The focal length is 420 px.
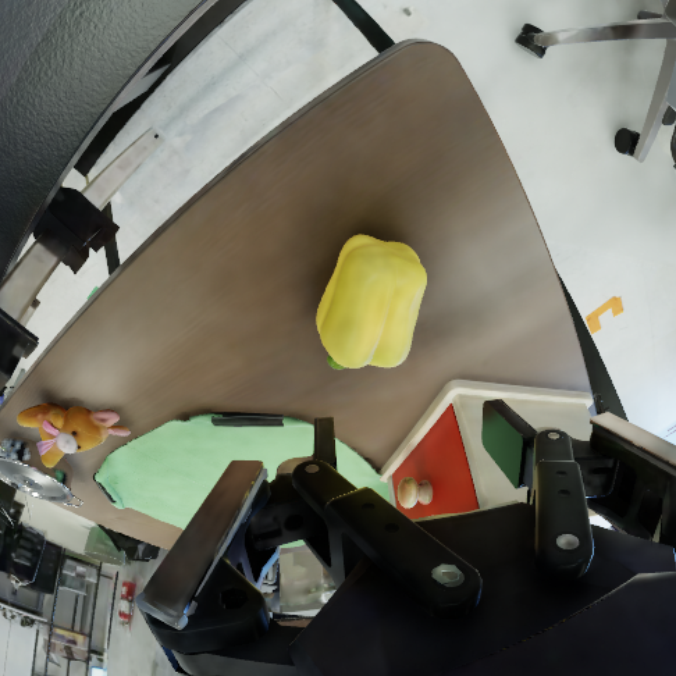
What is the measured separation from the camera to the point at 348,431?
0.318 metres

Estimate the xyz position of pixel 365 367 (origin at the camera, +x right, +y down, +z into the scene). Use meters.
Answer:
(0.017, 0.019, 0.263)

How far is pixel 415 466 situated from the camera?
12.56 inches

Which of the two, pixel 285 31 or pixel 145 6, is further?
pixel 285 31

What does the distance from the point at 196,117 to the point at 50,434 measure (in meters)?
0.741

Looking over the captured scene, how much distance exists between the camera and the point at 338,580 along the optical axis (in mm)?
99

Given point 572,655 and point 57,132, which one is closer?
point 572,655

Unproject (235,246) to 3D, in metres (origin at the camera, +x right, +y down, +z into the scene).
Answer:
(-0.049, -0.044, 0.192)

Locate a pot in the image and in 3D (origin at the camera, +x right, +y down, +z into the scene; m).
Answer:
(61,473), at (-0.271, 0.138, 0.333)

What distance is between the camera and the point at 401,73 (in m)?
0.138

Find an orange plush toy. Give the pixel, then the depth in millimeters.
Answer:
(88, 430), 273 millimeters

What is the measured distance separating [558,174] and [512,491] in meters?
0.948

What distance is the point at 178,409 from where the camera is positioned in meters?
0.287

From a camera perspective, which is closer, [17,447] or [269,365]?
[269,365]

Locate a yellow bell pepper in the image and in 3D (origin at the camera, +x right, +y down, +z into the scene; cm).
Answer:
(353, 323), at (0.7, -0.6, 18.0)

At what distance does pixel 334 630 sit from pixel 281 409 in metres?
0.232

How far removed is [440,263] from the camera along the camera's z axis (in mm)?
208

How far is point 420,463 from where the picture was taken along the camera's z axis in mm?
311

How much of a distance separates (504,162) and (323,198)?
0.085 m

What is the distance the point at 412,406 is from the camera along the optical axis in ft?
0.983
